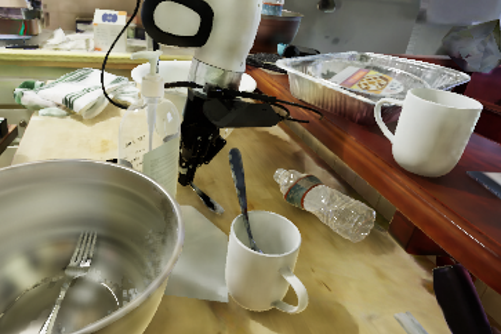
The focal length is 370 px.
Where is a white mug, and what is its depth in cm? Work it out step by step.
Location: (246, 275)
Opposite edges: (266, 211), (266, 310)
Size in the image = 310 - 211 = 99 px
Physical size ≈ 11.5 cm
Depth = focal length · physical size / size in the image = 370 · 11.5 / 99 = 43.0 cm
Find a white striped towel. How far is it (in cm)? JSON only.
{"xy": [73, 93], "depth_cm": 90.8}
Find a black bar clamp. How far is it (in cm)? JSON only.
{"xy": [461, 301], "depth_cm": 37.3}
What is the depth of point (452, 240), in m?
0.396
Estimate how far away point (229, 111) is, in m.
0.569
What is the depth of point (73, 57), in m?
1.463
